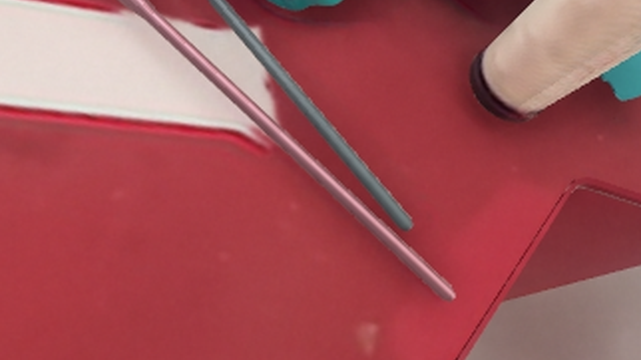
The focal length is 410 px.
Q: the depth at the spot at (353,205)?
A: The camera is separated from the spot at (353,205) by 7.7 cm.
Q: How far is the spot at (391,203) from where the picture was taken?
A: The distance from the camera to the spot at (391,203) comes out to 7.9 cm.
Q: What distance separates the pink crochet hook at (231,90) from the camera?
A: The image puts the pink crochet hook at (231,90) at a depth of 7.8 cm.
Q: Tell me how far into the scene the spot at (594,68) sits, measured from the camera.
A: The camera sees the spot at (594,68) at a depth of 6.8 cm.
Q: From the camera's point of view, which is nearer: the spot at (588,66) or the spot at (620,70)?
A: Between the spot at (588,66) and the spot at (620,70), the one that comes first in depth is the spot at (588,66).
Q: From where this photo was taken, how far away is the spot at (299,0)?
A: The spot at (299,0) is at a depth of 8.6 cm.
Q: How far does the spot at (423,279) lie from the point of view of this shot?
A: The distance from the camera to the spot at (423,279) is 7.7 cm.
